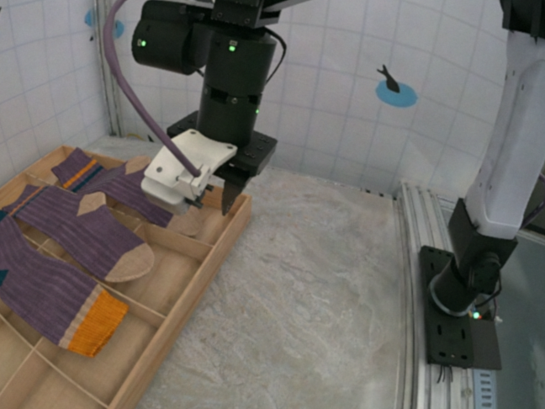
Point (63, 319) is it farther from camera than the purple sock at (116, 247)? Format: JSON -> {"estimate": false}
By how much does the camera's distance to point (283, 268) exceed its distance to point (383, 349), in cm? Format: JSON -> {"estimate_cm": 8.5}
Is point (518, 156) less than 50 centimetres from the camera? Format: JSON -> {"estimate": true}
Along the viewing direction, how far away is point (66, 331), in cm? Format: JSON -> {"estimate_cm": 22.7}
